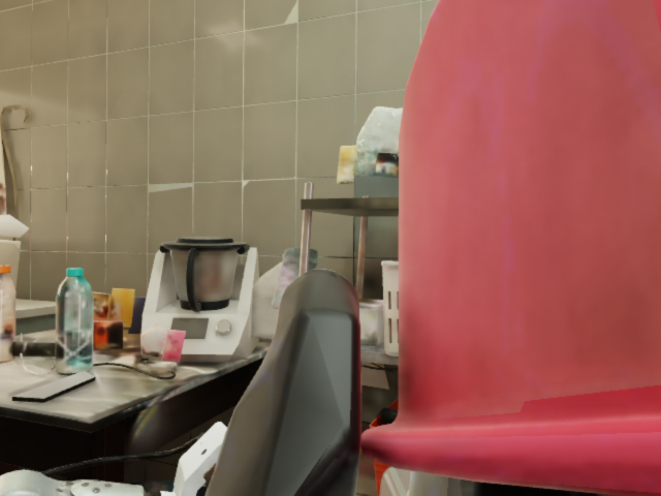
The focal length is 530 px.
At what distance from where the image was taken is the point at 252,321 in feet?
5.036

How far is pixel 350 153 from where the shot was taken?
1206mm

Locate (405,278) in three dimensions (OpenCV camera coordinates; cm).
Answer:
(1.2, 0.5, 8.5)

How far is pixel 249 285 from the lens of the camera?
1.536 meters

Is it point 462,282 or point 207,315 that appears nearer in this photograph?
point 462,282

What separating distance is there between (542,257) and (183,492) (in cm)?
45.5

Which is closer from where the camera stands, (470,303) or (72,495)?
(470,303)

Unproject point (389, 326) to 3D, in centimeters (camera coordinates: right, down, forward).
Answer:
(12.6, 16.6, 111.1)

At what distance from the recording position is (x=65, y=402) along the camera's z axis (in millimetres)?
1071

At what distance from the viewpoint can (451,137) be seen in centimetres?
6.5

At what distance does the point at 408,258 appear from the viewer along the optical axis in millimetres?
82

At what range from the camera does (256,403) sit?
0.201ft

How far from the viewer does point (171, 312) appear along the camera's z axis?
150.3 centimetres

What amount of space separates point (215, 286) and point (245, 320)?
0.449ft

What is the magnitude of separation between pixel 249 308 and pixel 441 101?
4.796 ft

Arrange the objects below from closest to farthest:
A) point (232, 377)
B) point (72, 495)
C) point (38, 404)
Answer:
point (72, 495)
point (38, 404)
point (232, 377)

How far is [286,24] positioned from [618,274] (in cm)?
181.8
